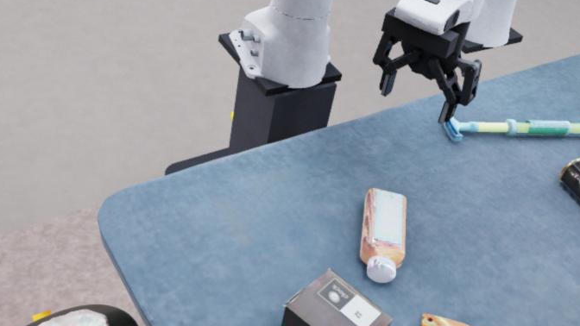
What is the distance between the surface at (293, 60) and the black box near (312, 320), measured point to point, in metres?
The segment joining the surface at (293, 60) and the black box near (312, 320) has a length of 0.605 m.

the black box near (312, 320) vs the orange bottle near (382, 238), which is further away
In this photo, of the black box near (312, 320) and the orange bottle near (382, 238), the more distant one is the orange bottle.

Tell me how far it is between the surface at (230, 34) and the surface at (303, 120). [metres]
A string stretched from the surface at (230, 34) to the surface at (303, 120) would measure 0.233 m.

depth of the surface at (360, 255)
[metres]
Relative to the camera, the surface at (360, 255) sits at a depth of 1.055 m.

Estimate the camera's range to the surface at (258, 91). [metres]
The surface at (258, 91) is at a depth of 1.394 m.

